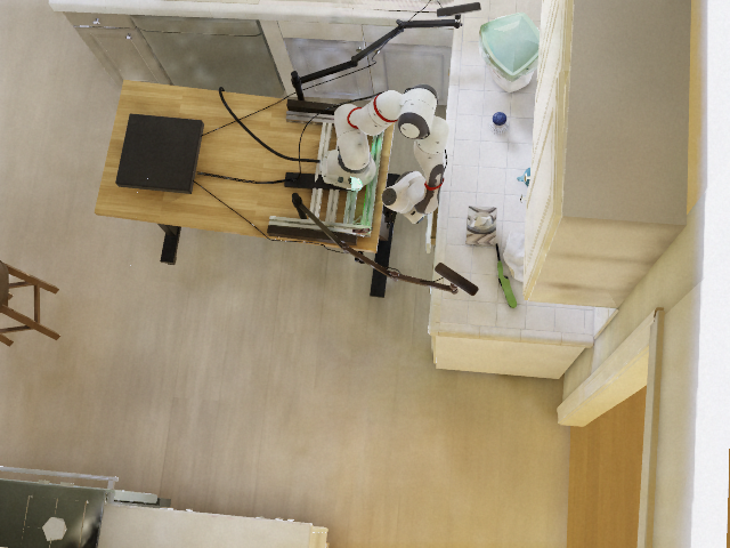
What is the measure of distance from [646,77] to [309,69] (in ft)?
8.006

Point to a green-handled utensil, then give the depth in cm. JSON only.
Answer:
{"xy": [511, 301], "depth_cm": 355.6}

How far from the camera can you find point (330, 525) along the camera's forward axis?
431.6 cm

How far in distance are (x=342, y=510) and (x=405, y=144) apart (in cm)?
186.2

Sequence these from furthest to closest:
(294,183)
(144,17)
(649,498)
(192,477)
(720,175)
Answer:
1. (192,477)
2. (144,17)
3. (294,183)
4. (649,498)
5. (720,175)

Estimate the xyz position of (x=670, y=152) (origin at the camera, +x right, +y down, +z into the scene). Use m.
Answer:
(0.740, -0.294, 2.241)

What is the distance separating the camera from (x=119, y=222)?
15.746ft

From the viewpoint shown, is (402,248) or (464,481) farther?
(402,248)

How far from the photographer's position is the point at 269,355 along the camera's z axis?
14.930ft

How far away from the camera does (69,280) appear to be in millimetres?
4737

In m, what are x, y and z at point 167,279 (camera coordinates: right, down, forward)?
(-1.005, 0.026, 4.697)

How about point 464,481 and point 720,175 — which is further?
point 464,481

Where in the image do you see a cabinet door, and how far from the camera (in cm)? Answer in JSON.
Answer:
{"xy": [551, 168], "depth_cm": 234.7}

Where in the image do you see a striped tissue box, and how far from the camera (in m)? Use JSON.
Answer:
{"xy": [481, 230], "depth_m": 3.524}

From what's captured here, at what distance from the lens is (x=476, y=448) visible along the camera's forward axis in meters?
4.355

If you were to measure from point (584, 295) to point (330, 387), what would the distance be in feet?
6.042

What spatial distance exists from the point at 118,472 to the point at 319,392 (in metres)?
1.046

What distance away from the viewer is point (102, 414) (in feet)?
14.895

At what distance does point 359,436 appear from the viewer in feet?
14.476

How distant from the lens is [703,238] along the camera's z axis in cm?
204.1
